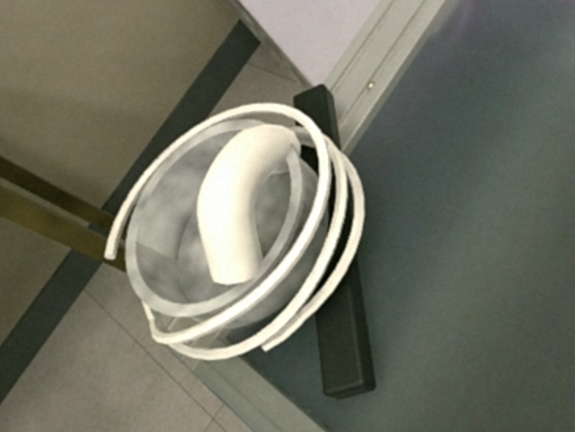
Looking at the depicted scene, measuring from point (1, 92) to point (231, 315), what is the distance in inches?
51.99

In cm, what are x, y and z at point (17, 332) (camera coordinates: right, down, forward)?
(-70.6, 31.0, 172.3)

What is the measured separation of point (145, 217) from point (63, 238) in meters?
0.784

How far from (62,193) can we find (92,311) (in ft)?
1.157

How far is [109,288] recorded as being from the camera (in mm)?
1742

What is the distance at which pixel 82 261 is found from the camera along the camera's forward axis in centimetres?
176.1

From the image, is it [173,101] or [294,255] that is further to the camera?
[173,101]

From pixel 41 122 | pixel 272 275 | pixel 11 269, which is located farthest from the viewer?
pixel 11 269

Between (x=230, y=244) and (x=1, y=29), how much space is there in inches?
51.03

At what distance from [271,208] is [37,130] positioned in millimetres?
1282

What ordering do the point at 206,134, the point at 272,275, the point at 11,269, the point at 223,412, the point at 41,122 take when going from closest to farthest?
the point at 272,275
the point at 206,134
the point at 223,412
the point at 41,122
the point at 11,269

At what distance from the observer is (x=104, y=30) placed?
1561 millimetres

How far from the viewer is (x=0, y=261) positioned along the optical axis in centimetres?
162.9

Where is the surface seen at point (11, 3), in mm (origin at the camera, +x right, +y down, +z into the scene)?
(-593, -463, 1412)

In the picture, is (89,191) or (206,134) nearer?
(206,134)

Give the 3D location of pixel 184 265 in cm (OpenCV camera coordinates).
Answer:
(-7.3, 3.6, 45.4)

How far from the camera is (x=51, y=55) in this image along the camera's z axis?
1.508 m

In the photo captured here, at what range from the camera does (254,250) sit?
35.5 centimetres

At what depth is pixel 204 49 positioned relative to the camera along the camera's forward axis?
1.754 meters

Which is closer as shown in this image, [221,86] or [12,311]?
[12,311]

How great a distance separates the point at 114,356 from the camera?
1.619 meters

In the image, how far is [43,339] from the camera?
5.847 ft

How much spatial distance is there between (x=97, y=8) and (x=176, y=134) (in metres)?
0.398
